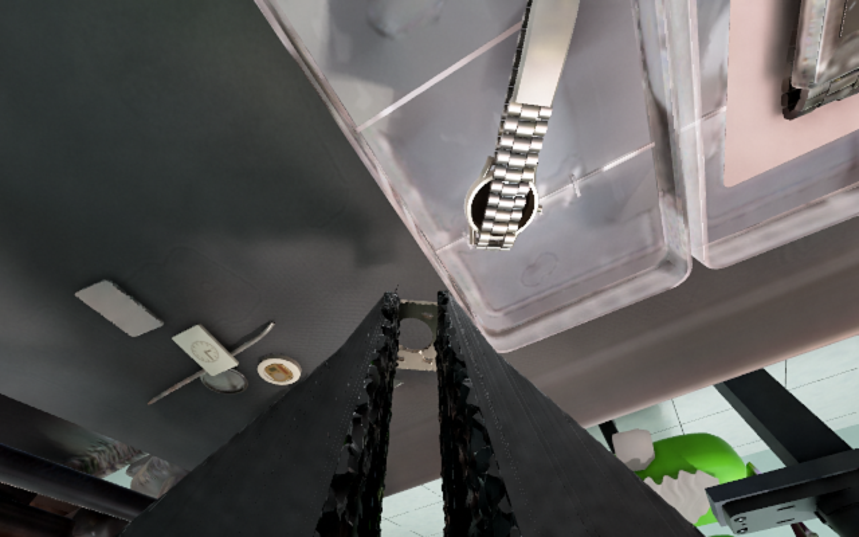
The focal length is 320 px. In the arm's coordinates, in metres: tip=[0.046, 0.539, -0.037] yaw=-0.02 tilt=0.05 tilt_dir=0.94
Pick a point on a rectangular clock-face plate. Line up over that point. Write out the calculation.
Rectangular clock-face plate: pixel (199, 336)
Where the gripper would land: (415, 242)
Error right in the picture ≈ -0.104 m
Error up in the picture ≈ -0.052 m
Picture right, in the arm's axes = (cos(yaw), sin(yaw)) = (cos(-0.02), sin(-0.02)) = (1.000, -0.020)
Picture up, in the arm's axes = (-sin(yaw), cos(yaw)) = (0.020, 1.000)
Move = error right × picture right + error up × picture up = -0.104 × (1.000, -0.020) + (-0.052) × (0.020, 1.000) = (-0.105, -0.050) m
Goal = tip + move = (0.046, 0.539) + (-0.105, -0.050) = (-0.059, 0.489) m
Distance to move = √((-0.105)² + (-0.050)²) = 0.116 m
Lined up before moving (within 0.02 m)? 0.116 ≥ 0.02, so no
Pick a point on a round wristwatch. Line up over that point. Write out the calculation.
Round wristwatch: pixel (497, 211)
Where the gripper would land: (415, 242)
Error right in the picture ≈ 0.029 m
Error up in the picture ≈ 0.020 m
Picture right, in the arm's axes = (cos(yaw), sin(yaw)) = (cos(-0.02), sin(-0.02)) = (1.000, -0.020)
Picture up, in the arm's axes = (-sin(yaw), cos(yaw)) = (0.020, 1.000)
Move = error right × picture right + error up × picture up = 0.029 × (1.000, -0.020) + 0.020 × (0.020, 1.000) = (0.029, 0.019) m
Goal = tip + move = (0.046, 0.539) + (0.029, 0.019) = (0.075, 0.558) m
Distance to move = √(0.029² + 0.019²) = 0.035 m
Lined up before moving (within 0.02 m)? 0.035 ≥ 0.02, so no
